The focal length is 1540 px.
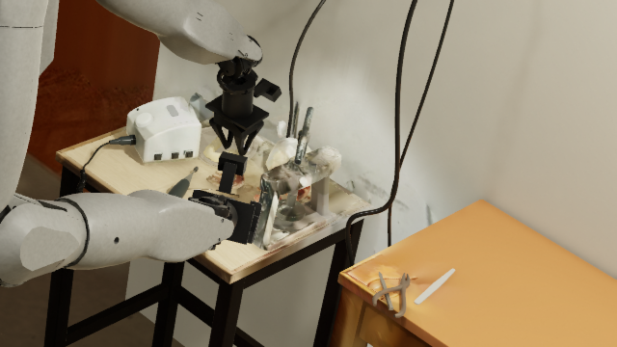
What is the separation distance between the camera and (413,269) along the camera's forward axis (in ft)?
8.205

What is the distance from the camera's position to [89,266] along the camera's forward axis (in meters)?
2.096

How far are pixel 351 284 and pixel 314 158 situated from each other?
344 millimetres

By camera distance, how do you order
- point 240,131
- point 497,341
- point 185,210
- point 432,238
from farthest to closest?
point 240,131 → point 432,238 → point 497,341 → point 185,210

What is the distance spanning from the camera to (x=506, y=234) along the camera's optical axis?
8.654 feet

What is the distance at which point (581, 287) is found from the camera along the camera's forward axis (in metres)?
2.540

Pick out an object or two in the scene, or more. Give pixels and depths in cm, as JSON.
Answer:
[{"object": "pliers", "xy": [402, 287], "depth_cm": 243.4}, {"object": "grey dental drill handpiece", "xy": [176, 190], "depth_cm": 275.3}, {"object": "white machine housing", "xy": [148, 123], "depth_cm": 285.1}, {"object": "flat light grey bar", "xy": [420, 299], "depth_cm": 243.1}]

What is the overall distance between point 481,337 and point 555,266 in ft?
0.887

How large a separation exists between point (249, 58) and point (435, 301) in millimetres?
595

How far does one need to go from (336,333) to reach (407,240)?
0.652 ft

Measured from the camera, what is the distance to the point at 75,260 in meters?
2.131

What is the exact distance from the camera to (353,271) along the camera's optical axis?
246.7 cm

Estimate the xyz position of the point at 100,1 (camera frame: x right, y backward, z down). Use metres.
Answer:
(-0.350, -2.594, -0.290)

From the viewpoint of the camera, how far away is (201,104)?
2.878 meters

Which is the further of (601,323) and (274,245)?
(274,245)

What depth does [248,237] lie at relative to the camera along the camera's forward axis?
2.466 metres

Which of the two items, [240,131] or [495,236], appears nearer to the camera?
[495,236]

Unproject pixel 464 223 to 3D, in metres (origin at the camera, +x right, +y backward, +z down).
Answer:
(0.268, -2.646, 0.085)
